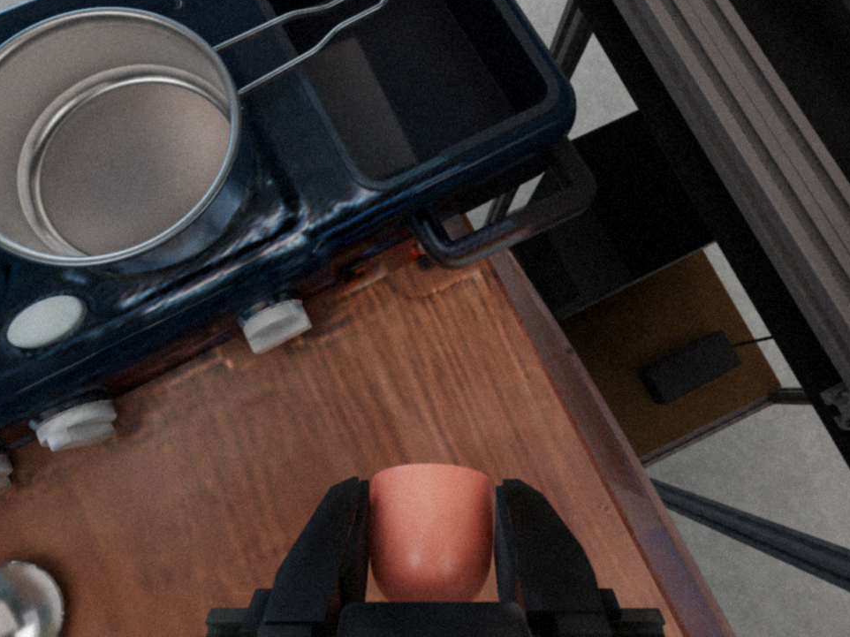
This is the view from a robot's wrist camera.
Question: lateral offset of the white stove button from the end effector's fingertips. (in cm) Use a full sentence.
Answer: The side offset from the fingertips to the white stove button works out to 14.7 cm left.

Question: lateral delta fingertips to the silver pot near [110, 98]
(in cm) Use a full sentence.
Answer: To line the gripper up with the silver pot, it needs to move 13.3 cm left.

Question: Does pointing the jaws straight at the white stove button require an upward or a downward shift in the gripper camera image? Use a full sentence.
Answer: For pointing at the white stove button, the required shift in the wrist image is up.

